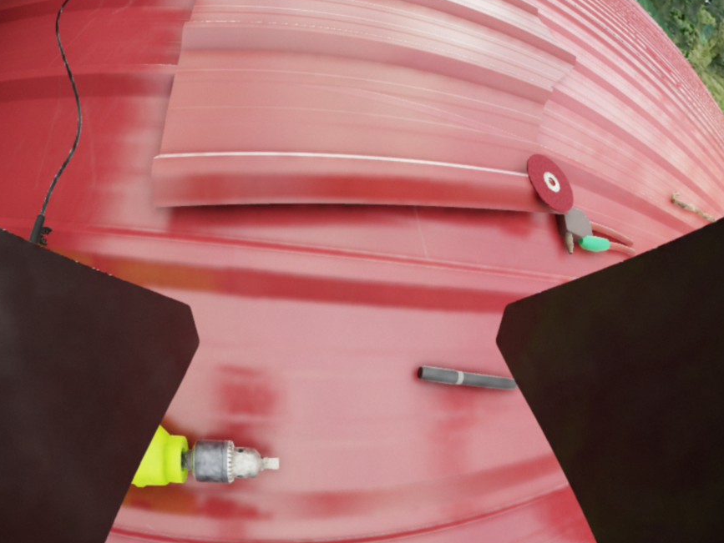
How far into the scene is the marker @ column 479, row 382, counting from the camera? Tell me briefly.
=> Roughly 38.7 cm from the viewpoint.
What's nearer the camera in this picture, the cutting disc @ column 549, row 193 or the loose red roofing sheet @ column 377, row 18? Tell me briefly.
=> The cutting disc, it seems.
Along the viewing direction, how far away is the surface at column 240, row 388? Tell me briefly.
=> Somewhere near 31.9 cm.
What's the camera's distance to the black power cord @ column 37, row 233? Answer in a sentence.
=> It's roughly 25.3 cm from the lens.
Tell me the distance from the camera to the surface at column 28, row 47. Tell me briefly.
=> 34.5 cm, roughly.
Roughly how much farther back than the surface at column 196, row 171 is the surface at column 421, row 160? Answer in a sentence.
=> Depth difference is 12.9 cm.
Which has the larger distance to the camera, the surface at column 207, row 88 or the surface at column 650, row 449? Answer in a sentence.
=> The surface at column 207, row 88 is the farther one.
